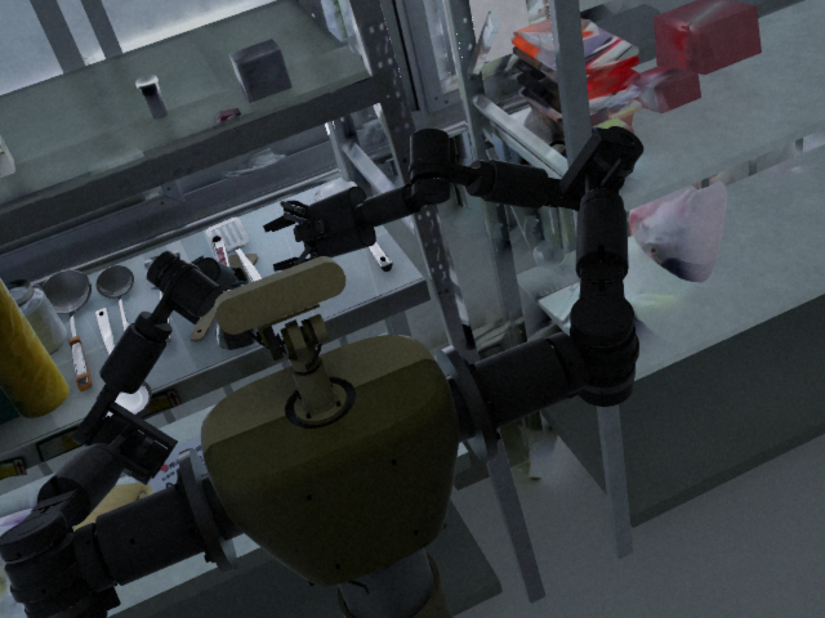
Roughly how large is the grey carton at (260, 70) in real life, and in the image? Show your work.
Real size ~ 8.1 cm
Edge pixels: (252, 46), (269, 95)
Apparent size = sqrt((269 - 252)**2 + (95 - 46)**2) = 52 px
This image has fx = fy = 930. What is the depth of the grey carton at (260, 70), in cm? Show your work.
Distance from the camera = focal length * real size / apparent size = 930 * 8.1 / 52 = 144.9 cm
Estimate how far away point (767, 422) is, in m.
2.539
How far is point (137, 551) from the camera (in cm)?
114.0
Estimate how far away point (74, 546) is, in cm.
114.3
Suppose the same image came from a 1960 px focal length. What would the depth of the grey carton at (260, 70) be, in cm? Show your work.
Distance from the camera = focal length * real size / apparent size = 1960 * 8.1 / 52 = 305.3 cm
